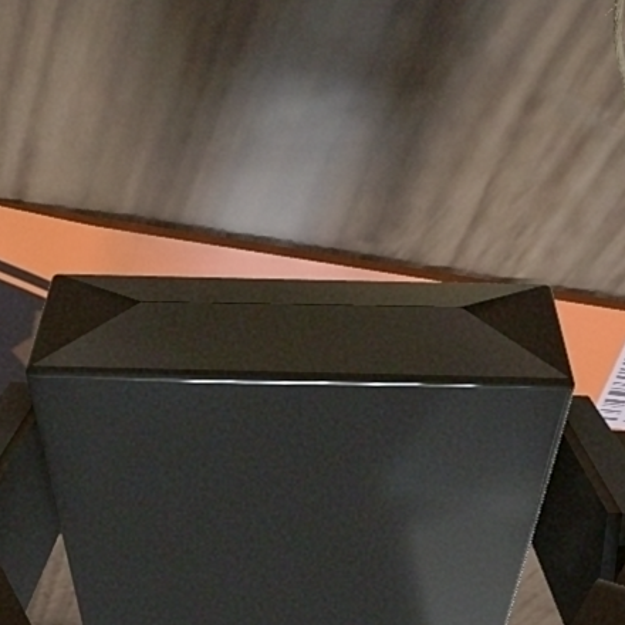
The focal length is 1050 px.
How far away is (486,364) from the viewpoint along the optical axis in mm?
130

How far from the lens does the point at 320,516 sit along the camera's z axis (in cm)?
14.7

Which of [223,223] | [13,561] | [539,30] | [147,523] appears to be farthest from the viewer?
[223,223]

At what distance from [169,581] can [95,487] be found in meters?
0.024

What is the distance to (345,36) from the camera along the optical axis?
21.9cm

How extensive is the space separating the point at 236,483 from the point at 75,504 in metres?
0.023

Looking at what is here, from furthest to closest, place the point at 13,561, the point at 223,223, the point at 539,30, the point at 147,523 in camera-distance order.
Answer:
1. the point at 223,223
2. the point at 539,30
3. the point at 147,523
4. the point at 13,561

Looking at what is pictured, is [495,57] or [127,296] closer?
[127,296]

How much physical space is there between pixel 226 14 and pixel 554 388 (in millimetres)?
123

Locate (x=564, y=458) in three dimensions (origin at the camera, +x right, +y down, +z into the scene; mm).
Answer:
(32, 18, 134)

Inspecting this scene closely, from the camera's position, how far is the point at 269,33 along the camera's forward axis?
219mm

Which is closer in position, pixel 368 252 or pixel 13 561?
pixel 13 561

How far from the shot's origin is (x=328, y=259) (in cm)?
25.4

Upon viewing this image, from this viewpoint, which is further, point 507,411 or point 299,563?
point 299,563

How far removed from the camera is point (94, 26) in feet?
0.718

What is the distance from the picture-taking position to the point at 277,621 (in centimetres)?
16.6

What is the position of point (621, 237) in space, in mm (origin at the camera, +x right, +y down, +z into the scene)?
(74, -18, 251)

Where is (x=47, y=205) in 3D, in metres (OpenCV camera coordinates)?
(-0.063, -0.026, 0.248)

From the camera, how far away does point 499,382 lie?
0.128 meters

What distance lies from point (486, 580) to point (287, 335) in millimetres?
53

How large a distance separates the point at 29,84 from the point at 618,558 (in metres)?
0.166

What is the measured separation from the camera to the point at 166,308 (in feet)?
0.443

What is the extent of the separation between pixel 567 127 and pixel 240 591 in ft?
0.425
